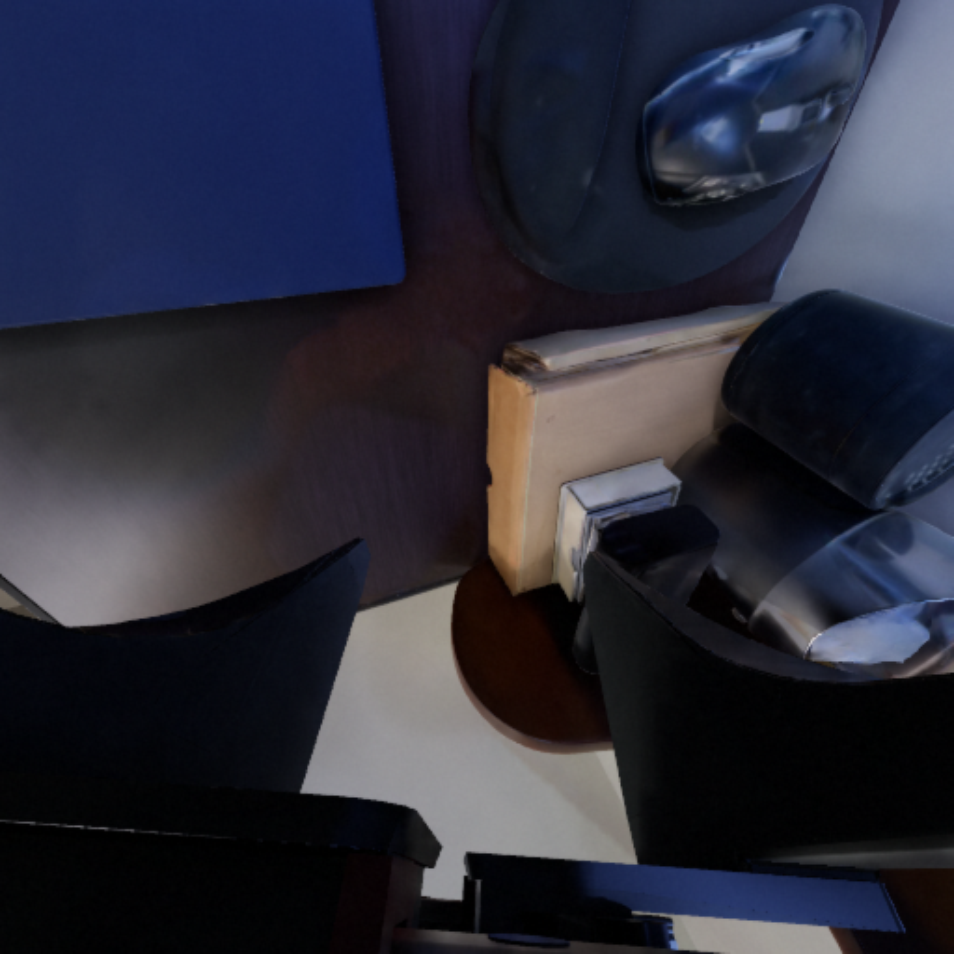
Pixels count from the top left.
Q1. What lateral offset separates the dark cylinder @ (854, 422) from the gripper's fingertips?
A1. right by 19.2 cm

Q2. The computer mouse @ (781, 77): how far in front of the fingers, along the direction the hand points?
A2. 19.0 cm

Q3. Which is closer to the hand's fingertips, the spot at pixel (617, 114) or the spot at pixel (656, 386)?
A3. the spot at pixel (656, 386)

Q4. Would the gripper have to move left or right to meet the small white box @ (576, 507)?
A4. right

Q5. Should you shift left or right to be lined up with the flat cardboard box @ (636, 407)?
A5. right

